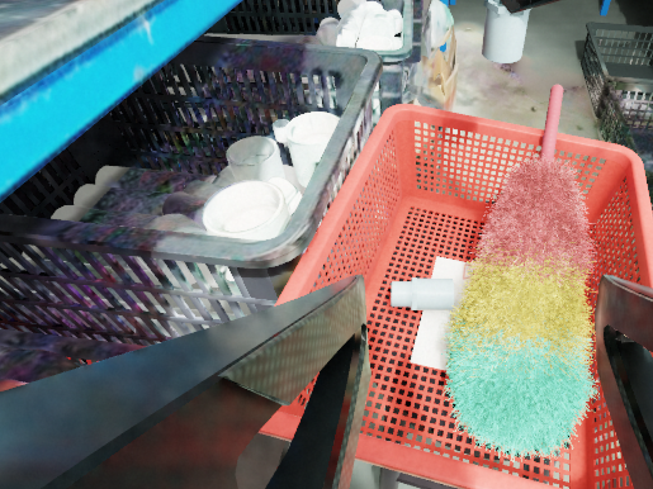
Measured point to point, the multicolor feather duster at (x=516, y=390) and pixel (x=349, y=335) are 27.4 cm apart.
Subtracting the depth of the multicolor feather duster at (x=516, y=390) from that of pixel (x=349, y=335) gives -21.9 cm.
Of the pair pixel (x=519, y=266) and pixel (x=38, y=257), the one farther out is pixel (x=38, y=257).
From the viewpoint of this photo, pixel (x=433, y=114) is 44.4 cm away.
